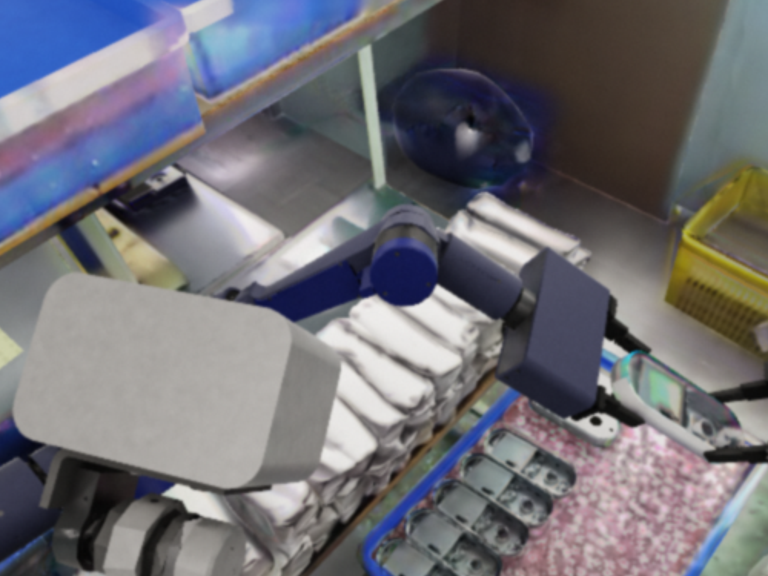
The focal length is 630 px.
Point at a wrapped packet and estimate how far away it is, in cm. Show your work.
Position in the image: (375, 358)
Endpoints: (332, 321), (429, 412)
Apparent span = √((429 − 332)² + (412 − 321)²) = 133 px
Actual span ≈ 20.4 cm
Distance = focal length × actual span / apparent span = 630 × 20.4 / 133 = 96.6 cm
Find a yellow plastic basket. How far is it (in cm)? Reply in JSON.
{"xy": [704, 269], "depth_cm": 185.7}
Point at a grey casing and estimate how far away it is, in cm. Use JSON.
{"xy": [681, 424], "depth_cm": 64.7}
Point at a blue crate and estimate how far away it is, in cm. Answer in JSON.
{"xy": [14, 145], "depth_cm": 53.3}
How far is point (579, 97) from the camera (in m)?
2.233
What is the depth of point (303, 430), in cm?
26.5
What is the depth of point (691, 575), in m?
0.979
